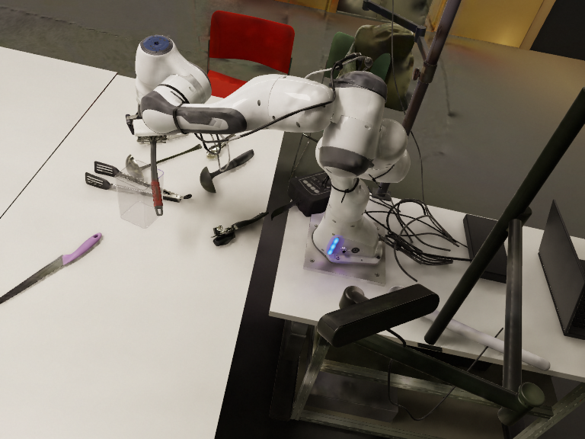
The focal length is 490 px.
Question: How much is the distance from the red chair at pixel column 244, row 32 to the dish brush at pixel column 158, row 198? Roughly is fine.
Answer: 1.7 m

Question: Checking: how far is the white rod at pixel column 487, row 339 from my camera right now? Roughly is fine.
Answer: 1.4 m

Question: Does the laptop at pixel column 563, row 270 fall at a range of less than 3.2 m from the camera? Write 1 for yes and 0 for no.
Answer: 1

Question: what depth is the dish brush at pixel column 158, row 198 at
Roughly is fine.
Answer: 1.3 m

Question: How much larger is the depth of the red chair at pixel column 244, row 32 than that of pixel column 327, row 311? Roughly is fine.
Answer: 1.3 m

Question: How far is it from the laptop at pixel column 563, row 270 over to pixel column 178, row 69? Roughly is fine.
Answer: 1.2 m

